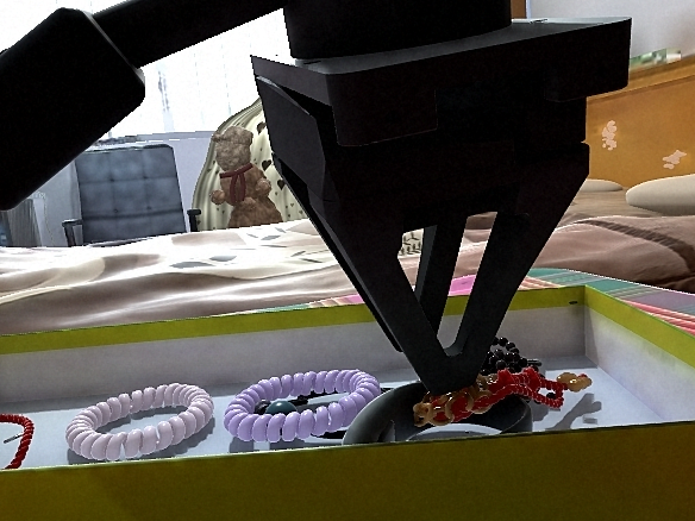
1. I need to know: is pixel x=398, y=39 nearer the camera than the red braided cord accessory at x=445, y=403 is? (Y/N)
Y.
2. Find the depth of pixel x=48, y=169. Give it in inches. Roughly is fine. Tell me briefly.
Depth: 5 in.
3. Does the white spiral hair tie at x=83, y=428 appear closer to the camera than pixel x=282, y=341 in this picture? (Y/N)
Y.
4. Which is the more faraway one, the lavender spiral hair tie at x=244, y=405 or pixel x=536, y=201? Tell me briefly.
The lavender spiral hair tie at x=244, y=405, by depth.
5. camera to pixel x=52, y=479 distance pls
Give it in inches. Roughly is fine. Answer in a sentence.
That's 5 in.
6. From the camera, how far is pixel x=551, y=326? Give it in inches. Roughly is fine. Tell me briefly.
Estimated at 11 in.
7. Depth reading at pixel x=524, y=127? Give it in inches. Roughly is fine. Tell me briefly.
Maybe 6 in.
